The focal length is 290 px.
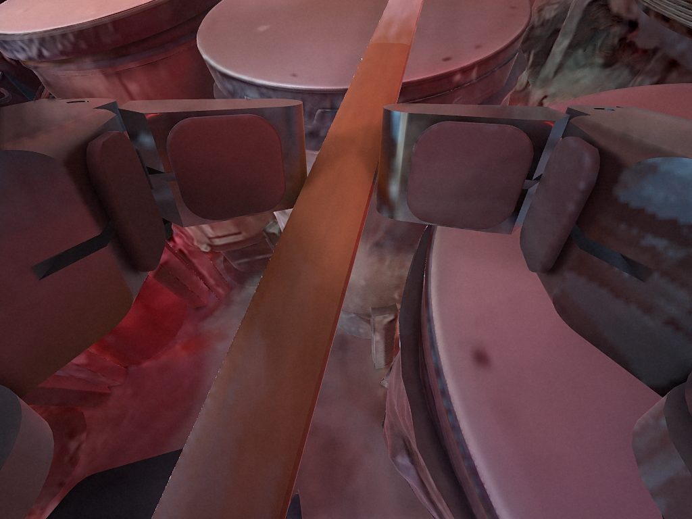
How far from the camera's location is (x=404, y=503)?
71.9cm

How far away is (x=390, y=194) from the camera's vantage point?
95mm

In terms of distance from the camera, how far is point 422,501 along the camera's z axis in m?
0.434

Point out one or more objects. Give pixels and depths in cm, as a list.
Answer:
- long wooden stick [232,453]: 5.9 cm

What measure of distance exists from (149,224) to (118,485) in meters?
0.794

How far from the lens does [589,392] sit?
117 millimetres

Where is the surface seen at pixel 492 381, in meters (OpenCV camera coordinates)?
(0.062, 0.051, 0.123)

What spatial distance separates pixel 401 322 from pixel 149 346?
1.055 meters

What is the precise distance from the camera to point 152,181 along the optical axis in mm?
89

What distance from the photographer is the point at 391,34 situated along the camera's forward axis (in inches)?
6.60

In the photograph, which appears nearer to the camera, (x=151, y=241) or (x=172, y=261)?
(x=151, y=241)

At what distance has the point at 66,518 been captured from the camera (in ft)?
1.831

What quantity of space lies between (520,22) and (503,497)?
392 mm

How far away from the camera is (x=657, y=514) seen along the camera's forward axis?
9.7 centimetres

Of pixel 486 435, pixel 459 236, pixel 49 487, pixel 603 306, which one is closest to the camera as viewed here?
pixel 603 306

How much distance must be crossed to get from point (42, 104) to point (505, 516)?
0.185 metres

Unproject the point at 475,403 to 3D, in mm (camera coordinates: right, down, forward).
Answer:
(53, 59, 119)

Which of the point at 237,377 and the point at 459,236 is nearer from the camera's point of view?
the point at 237,377
